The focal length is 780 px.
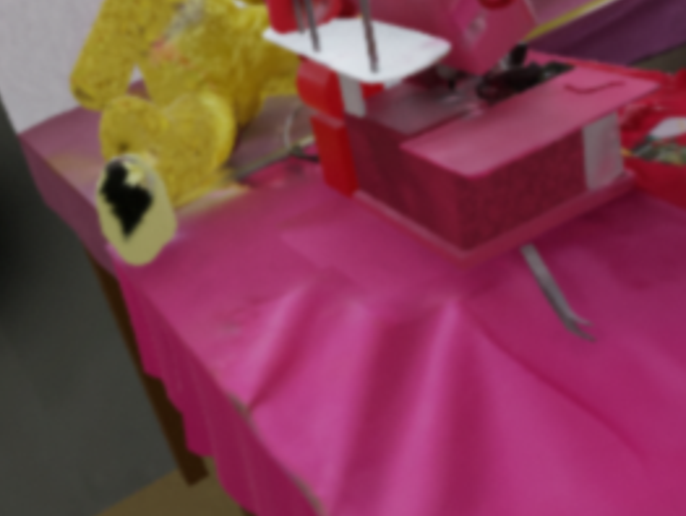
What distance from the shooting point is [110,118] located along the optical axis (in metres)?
0.697

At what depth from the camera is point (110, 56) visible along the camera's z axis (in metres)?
0.779

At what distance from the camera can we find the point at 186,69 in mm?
824

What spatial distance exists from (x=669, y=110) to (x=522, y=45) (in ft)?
0.562

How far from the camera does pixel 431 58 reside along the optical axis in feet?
1.704

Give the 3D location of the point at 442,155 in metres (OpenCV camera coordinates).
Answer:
(0.063, -0.071, 0.560)

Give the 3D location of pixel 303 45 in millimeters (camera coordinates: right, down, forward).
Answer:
(-34, -163, 606)

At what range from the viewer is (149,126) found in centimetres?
69.7

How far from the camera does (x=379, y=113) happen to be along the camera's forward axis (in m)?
0.635

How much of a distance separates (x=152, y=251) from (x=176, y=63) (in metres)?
0.252

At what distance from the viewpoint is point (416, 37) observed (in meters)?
0.559

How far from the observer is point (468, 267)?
0.588 metres

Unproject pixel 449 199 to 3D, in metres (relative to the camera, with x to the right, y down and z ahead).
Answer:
(0.071, -0.041, 0.578)

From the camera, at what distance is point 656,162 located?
0.666 metres
